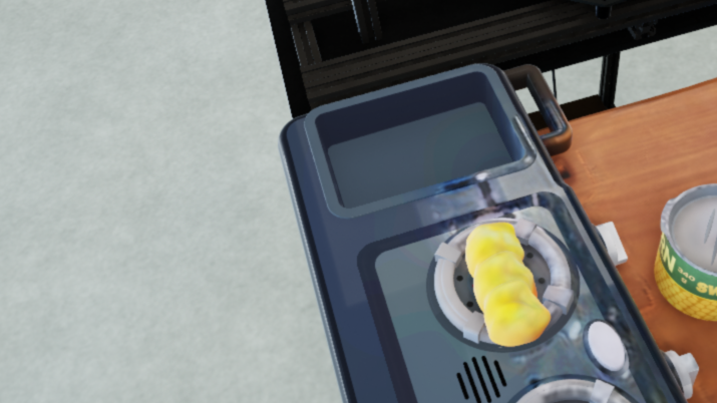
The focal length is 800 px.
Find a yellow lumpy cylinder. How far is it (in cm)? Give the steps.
Pixel: (497, 257)
Edge pixels: (485, 224), (525, 343)
Apparent size = sqrt((525 - 485)^2 + (343 - 224)^2) = 126 px
Actual size ≈ 7.5 cm
Distance from the camera = focal length * actual size / apparent size = 800 * 7.5 / 126 = 47.6 cm
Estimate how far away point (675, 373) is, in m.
0.448
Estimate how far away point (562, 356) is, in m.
0.455
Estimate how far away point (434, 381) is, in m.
0.454
